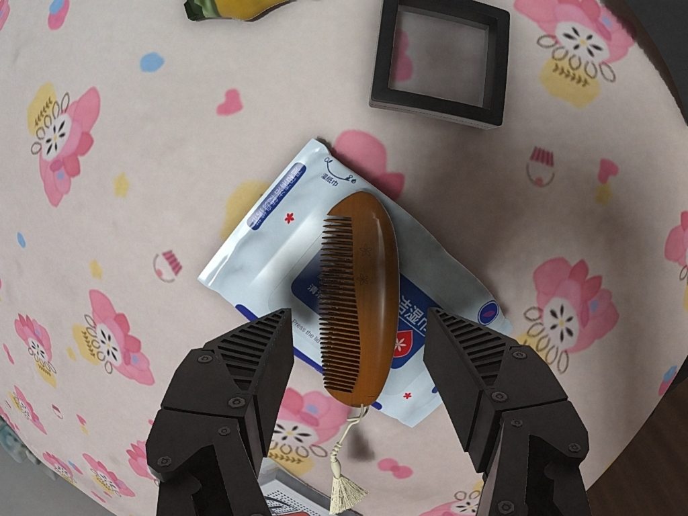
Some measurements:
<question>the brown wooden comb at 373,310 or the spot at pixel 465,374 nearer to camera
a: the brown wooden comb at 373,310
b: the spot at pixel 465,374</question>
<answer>b</answer>
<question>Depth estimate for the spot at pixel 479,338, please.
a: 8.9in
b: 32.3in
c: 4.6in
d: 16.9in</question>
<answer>c</answer>
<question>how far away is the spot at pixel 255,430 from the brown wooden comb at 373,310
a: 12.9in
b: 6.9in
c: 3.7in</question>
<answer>c</answer>
